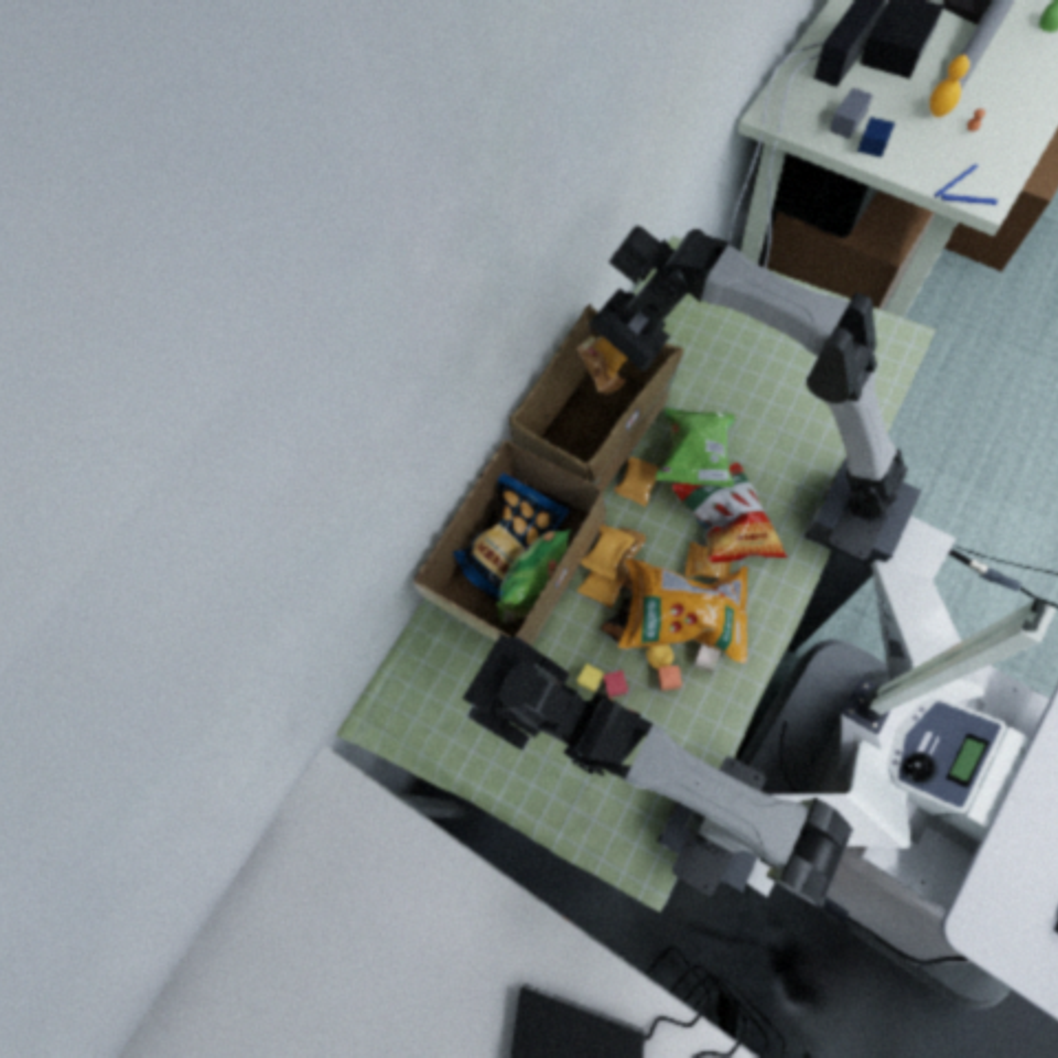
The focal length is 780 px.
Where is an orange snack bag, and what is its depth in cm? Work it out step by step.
Pixel: (684, 602)
Endpoints: (630, 606), (746, 615)
Size in the image = sqrt((746 - 630)^2 + (615 - 606)^2) = 116 px
True size: about 20.6 cm
Distance from the camera = focal length * true size / size in the image = 780 * 20.6 / 116 = 138.5 cm
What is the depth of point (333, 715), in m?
1.330
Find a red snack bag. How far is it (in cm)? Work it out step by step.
Pixel: (715, 510)
Endpoints: (703, 534), (760, 505)
Size in the image = sqrt((760 - 703)^2 + (534 - 505)^2) = 64 px
True size: about 11.7 cm
Distance from the camera = focal length * true size / size in the image = 780 * 11.7 / 64 = 142.6 cm
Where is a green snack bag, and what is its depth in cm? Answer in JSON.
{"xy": [686, 463], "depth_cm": 142.2}
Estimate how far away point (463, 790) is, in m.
1.335
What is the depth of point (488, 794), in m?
1.320
